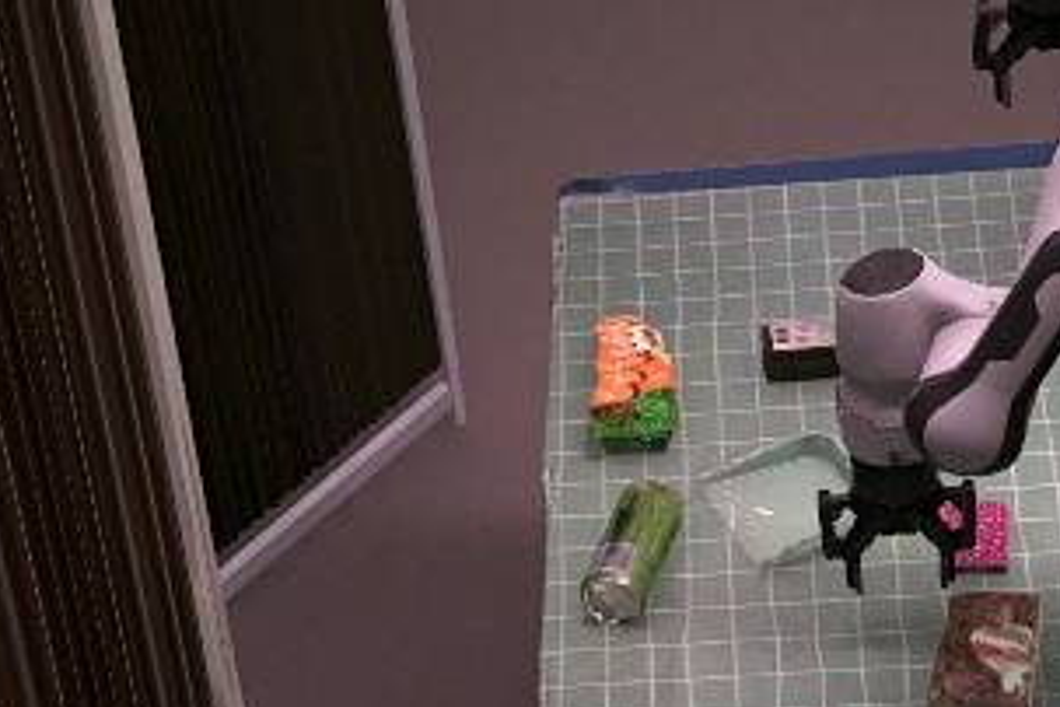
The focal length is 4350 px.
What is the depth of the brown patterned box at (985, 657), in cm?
381.2
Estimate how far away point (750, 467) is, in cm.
402.5
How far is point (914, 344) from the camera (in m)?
3.591
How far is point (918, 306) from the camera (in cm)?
357.3
